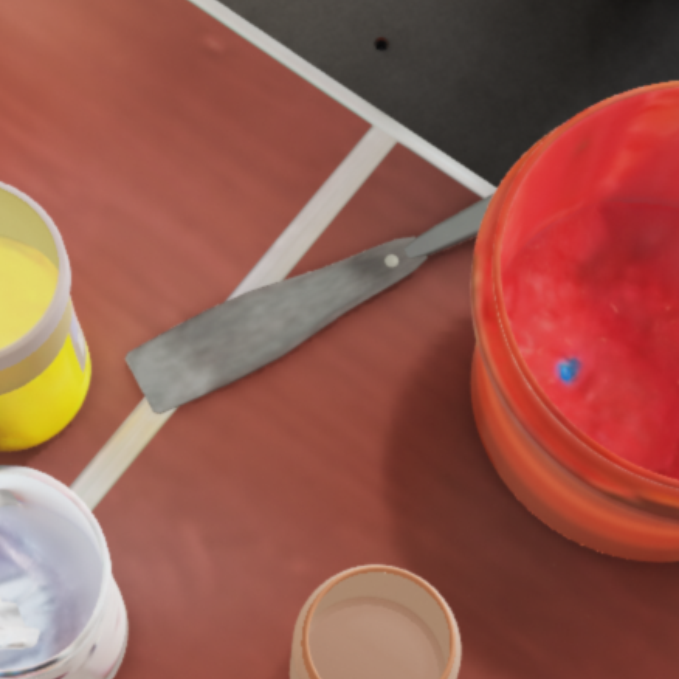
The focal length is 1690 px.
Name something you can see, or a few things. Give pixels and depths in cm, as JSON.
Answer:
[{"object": "white paint cup", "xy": [79, 606], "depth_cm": 83.8}, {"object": "small translucent jar", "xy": [360, 623], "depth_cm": 93.5}, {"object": "dark grey spatula", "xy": [315, 298], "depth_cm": 100.3}]

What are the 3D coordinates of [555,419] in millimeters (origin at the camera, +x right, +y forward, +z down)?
(103, 811, 38)

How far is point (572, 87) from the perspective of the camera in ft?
4.569

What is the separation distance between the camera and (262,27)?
1401 millimetres

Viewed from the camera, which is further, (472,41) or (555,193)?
(472,41)

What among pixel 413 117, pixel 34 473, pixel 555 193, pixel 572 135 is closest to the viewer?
pixel 34 473

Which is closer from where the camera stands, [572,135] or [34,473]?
[34,473]

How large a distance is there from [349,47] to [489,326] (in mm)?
599

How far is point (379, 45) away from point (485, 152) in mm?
133

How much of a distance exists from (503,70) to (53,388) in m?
0.613

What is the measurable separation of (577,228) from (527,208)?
0.077 meters

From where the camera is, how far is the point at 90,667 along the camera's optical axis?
0.858 m

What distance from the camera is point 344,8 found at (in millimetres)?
1411

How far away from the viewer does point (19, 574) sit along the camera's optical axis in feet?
2.778

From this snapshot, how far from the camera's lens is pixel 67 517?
2.763ft

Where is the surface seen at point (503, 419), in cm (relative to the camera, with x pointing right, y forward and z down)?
(8.7, 90.7, 4.3)

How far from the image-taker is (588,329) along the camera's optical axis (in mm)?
971

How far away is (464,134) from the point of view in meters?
1.372
